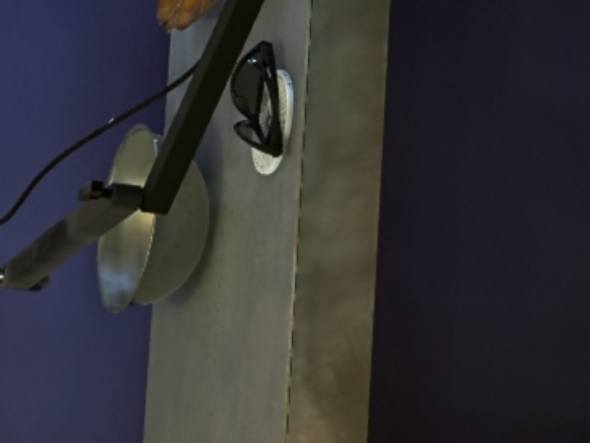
- Estimate how far from the lens pixel x=498, y=307 is.
- 4.53 m
- What's the spatial distance between the black sunglasses at x=261, y=54 and the white round coaster at x=263, y=161?
- 0.11 m
- What distance separates the white round coaster at x=263, y=161 from the camera?
- 4.05 m
- Camera-to-black sunglasses at x=261, y=54 range?
- 4.08 m
- What distance separates pixel x=67, y=349 from pixel x=464, y=98?
- 0.57 m
- Using depth, how far is pixel x=498, y=307 from pixel x=227, y=391?
- 0.54 m
- How far does pixel x=464, y=98 lie from the point of view of this shot?
- 4.58 m
- Tell me the distance between the camera and pixel x=80, y=10.
- 4.44 m
